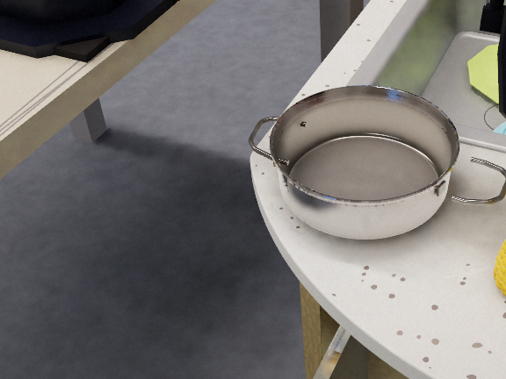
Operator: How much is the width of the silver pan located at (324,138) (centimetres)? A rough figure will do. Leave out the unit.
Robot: 10
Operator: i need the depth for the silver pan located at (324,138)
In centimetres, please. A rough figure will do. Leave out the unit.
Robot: 45
